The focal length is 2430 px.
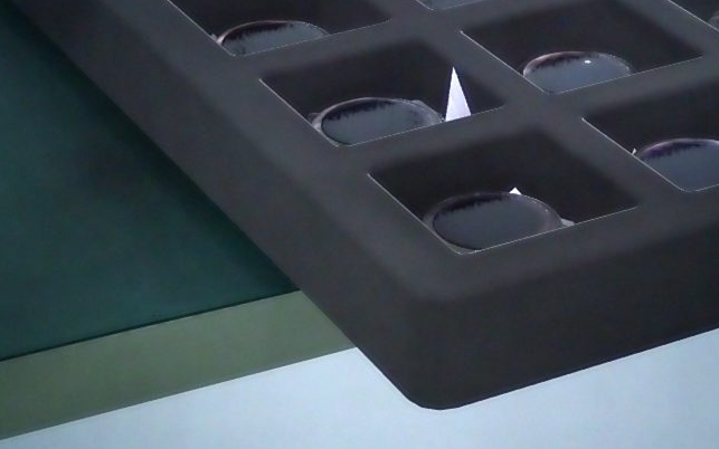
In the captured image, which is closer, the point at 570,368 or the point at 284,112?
the point at 570,368

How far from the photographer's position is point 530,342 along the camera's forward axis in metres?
0.646

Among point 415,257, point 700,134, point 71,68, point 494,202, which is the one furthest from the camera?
point 71,68

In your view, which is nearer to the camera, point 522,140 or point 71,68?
point 522,140

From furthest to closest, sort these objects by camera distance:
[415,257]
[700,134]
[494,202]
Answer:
[700,134] → [494,202] → [415,257]

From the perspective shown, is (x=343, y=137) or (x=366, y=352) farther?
(x=343, y=137)

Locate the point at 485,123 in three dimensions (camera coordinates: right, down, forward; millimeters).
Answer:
(37, -30, 714)

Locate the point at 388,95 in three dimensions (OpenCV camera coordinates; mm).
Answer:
(9, -41, 771)

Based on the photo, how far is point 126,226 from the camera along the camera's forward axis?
73.7 cm

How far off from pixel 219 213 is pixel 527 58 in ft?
0.393

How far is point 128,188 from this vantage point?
0.758m

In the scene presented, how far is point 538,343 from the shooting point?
64.8cm

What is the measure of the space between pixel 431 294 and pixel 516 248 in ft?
0.107

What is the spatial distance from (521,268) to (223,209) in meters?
0.133

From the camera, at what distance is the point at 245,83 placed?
741 millimetres

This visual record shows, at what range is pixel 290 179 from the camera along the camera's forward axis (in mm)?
687

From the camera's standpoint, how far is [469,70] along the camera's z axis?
0.745m

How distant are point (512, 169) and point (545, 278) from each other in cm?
8.1

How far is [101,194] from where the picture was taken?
755mm

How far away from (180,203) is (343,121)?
0.057m

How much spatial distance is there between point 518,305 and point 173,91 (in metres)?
0.165

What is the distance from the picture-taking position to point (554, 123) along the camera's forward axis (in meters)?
0.713

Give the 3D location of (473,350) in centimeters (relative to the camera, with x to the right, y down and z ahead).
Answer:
(3.0, 3.3, 63.8)
